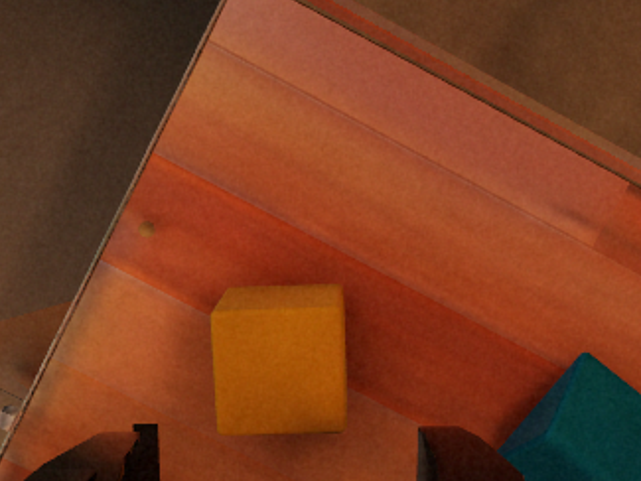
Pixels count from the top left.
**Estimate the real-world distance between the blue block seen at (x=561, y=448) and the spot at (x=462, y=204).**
roughly 2.5 in

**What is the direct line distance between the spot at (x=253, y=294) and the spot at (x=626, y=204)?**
About 3.7 in apart.

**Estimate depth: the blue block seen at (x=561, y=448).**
8.7 in.

